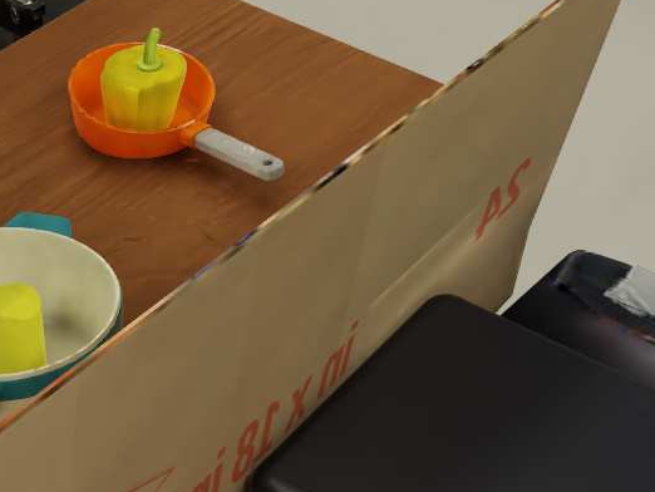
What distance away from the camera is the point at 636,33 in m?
2.553

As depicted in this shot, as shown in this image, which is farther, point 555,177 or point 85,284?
point 555,177

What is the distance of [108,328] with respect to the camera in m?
1.030

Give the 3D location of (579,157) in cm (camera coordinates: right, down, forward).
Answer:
(28.0, -9.8, 233.7)

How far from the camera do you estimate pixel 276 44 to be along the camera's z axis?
135.3cm

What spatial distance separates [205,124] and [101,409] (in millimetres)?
379

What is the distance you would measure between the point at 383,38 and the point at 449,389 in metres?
1.453

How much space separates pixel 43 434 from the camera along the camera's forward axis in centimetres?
85.1

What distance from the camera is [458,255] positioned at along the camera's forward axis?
3.919 ft

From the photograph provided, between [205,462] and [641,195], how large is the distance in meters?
1.345

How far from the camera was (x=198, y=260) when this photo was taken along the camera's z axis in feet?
3.833

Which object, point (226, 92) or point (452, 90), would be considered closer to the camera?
point (452, 90)

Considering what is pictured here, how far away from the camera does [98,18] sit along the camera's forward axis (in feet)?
4.510

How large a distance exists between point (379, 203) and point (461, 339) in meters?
0.146

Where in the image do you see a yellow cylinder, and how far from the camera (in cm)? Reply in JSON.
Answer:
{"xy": [14, 342], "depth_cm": 104.0}

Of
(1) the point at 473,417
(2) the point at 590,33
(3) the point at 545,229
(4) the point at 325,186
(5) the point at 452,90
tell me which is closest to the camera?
(4) the point at 325,186

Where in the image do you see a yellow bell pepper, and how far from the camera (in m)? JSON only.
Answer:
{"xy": [146, 93], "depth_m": 1.212}

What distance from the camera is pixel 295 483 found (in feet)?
3.461

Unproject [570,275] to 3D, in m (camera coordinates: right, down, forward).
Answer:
(0.151, 0.018, 1.313)
